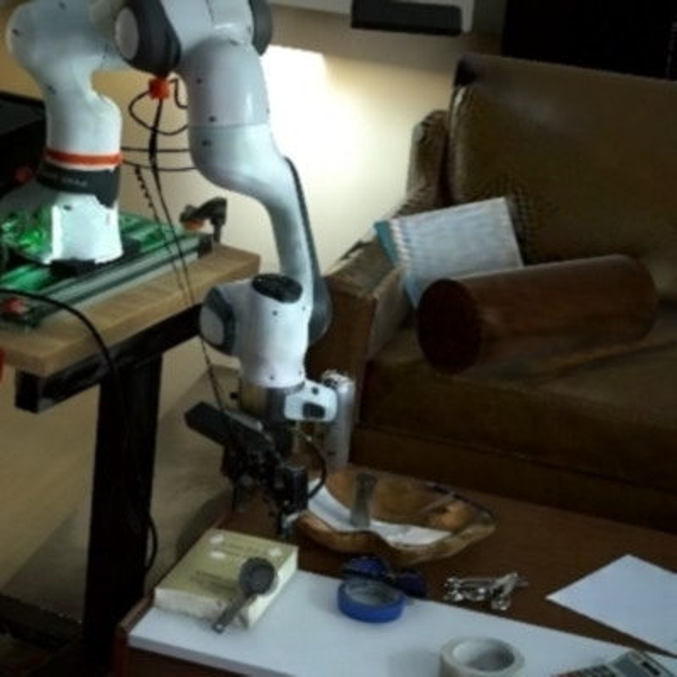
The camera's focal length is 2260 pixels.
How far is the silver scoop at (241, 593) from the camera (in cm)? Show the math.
True span ≈ 10.7 cm
Edges: (218, 617), (272, 563)
Span in pixels = sqrt((272 - 218)^2 + (617 - 563)^2) = 76 px
Depth = focal length * true span / span in pixels = 2260 * 10.7 / 76 = 318.2 cm
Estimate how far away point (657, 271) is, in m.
4.347
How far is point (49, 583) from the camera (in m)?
4.068
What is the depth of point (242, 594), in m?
3.074
